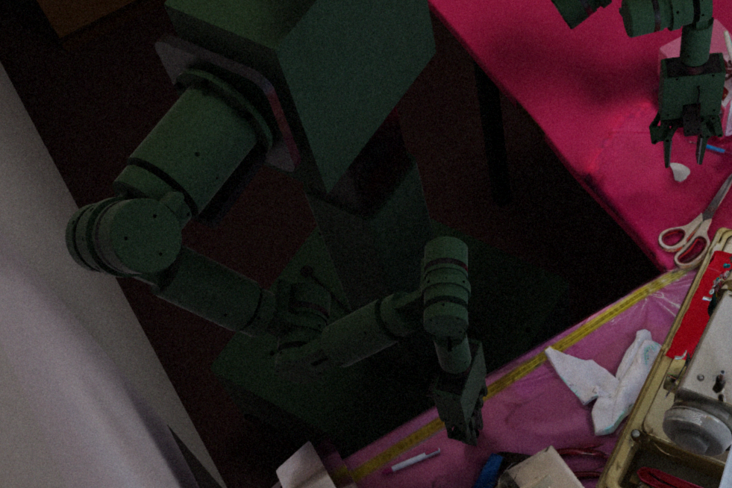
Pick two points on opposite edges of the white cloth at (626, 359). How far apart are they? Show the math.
Actual size ≈ 14.9 cm
Edges: (574, 392), (655, 341)
Size in the image = √((655 − 574)² + (392 − 341)²) = 96 px
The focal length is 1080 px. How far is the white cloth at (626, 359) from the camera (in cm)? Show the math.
Depth = focal length × actual size ÷ size in the image = 1080 × 14.9 ÷ 96 = 167.6 cm
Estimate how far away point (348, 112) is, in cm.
149.4
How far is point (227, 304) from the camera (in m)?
1.446
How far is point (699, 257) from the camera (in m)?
1.758
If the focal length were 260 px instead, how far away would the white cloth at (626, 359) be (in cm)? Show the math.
Depth = focal length × actual size ÷ size in the image = 260 × 14.9 ÷ 96 = 40.4 cm
